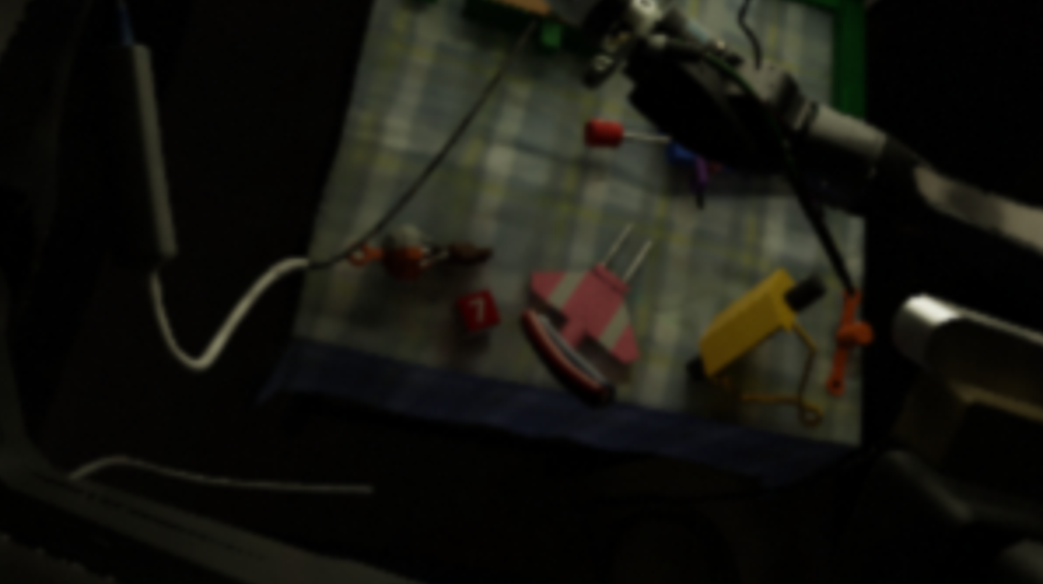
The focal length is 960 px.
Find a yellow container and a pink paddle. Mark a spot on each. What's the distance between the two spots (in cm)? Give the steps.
Yellow container: at (757, 323), depth ~ 75.5 cm
Pink paddle: at (582, 292), depth ~ 81.3 cm
Gap in the image plane ~ 13.7 cm
Depth gap = 81.3 - 75.5 = 5.8 cm
Straight-line distance = sqrt(gap in the image plane**2 + depth gap**2) = sqrt(13.7**2 + 5.8**2) = 14.9 cm
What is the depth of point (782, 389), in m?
0.85
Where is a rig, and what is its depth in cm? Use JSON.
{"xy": [852, 36], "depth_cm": 99.1}
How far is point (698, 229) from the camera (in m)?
0.88
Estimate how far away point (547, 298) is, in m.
0.80
